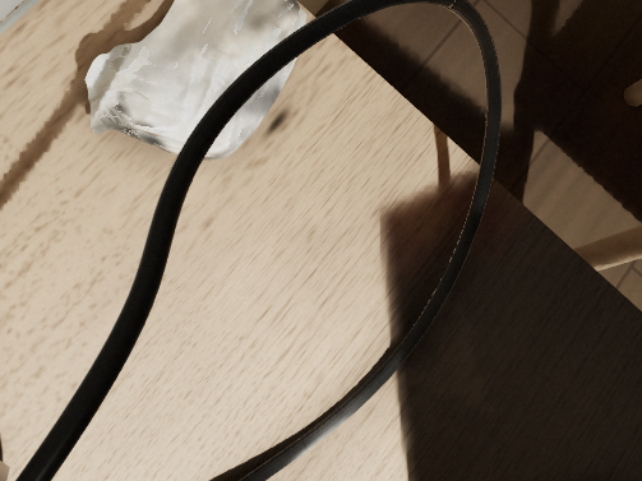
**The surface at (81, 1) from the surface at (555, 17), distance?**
Approximately 1073 millimeters.

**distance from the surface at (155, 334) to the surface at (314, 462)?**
My estimate is 60 millimeters.

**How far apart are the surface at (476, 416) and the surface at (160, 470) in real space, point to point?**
The distance is about 99 millimeters.

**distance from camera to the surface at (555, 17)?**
It's about 1241 millimeters away.

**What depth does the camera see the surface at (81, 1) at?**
273 millimeters or so.

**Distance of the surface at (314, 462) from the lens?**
Its depth is about 264 millimeters.

